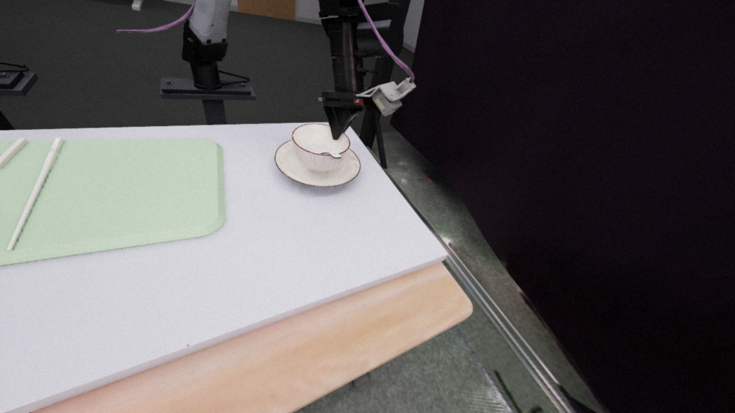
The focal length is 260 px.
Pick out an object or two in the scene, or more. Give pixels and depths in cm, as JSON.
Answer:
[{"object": "light green tray", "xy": [171, 195], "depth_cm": 41.8}, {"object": "white chopstick", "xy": [49, 162], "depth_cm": 40.5}, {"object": "white bowl", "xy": [303, 139], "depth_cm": 55.1}]

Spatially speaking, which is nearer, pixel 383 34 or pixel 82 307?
pixel 82 307

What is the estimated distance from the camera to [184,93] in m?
0.670

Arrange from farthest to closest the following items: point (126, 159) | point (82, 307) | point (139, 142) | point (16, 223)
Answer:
point (139, 142) > point (126, 159) > point (16, 223) > point (82, 307)

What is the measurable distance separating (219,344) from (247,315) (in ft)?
0.145

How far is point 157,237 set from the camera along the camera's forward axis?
1.204 ft

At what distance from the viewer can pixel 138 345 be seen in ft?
0.922

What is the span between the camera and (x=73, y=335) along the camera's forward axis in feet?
0.902

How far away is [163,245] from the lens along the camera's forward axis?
0.369 metres

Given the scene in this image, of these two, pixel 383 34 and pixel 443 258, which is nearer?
pixel 383 34

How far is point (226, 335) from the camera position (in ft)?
1.024

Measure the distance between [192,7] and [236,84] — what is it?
203 millimetres

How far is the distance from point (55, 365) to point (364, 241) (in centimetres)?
37.6

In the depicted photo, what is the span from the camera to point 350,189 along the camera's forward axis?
21.53 inches

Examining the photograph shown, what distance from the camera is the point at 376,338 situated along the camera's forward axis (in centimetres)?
36.0

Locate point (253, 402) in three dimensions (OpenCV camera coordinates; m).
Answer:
(-0.126, 0.217, 0.283)

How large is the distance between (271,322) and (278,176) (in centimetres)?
28.8

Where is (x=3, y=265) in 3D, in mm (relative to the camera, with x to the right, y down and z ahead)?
(-436, 71, 307)
